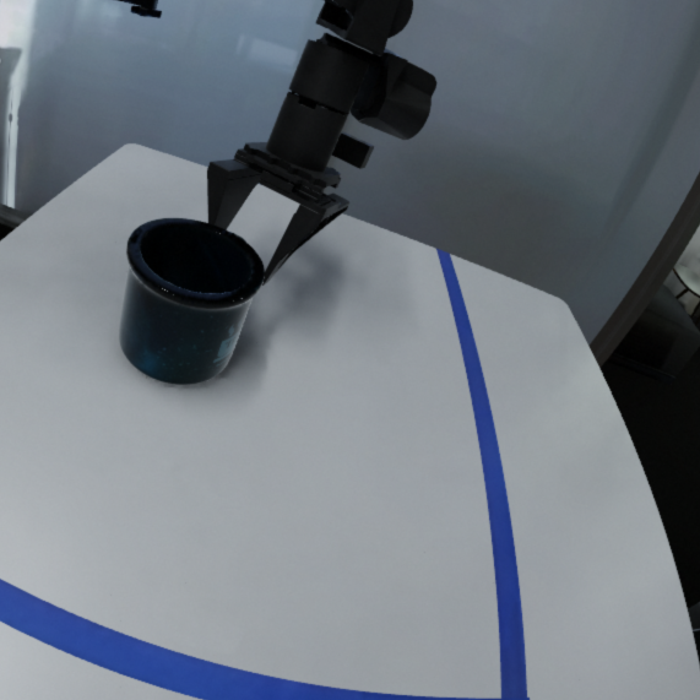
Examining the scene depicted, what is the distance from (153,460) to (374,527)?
0.163m

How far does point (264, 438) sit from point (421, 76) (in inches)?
12.94

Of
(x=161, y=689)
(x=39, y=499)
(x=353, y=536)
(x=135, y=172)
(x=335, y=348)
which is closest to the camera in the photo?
(x=161, y=689)

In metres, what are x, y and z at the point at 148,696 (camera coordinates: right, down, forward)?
(-0.091, 0.191, 0.202)

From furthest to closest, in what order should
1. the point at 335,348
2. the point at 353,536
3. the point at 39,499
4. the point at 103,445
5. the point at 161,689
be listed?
the point at 335,348, the point at 353,536, the point at 103,445, the point at 39,499, the point at 161,689

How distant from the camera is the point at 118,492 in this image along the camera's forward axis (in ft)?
0.919

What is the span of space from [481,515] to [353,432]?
13.1 cm

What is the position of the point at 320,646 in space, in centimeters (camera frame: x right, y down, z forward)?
(-0.9, 18.3, 26.5)

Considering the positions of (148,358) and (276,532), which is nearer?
(276,532)

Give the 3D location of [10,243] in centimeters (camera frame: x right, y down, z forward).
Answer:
(-32.5, -9.3, 38.1)

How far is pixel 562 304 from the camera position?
782 mm

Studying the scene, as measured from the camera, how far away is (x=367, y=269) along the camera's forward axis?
2.001 feet

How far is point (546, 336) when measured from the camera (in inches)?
26.42

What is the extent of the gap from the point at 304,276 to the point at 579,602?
17.14 inches

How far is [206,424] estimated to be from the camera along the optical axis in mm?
349

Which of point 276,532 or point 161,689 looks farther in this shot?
point 276,532

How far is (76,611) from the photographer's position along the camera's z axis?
0.216 metres

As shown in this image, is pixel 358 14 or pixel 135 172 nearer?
pixel 358 14

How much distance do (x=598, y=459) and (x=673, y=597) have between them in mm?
185

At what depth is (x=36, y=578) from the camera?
21.7 centimetres

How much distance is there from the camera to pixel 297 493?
0.340 metres

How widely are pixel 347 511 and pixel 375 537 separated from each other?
28mm

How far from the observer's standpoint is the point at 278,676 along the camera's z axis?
24.2 cm
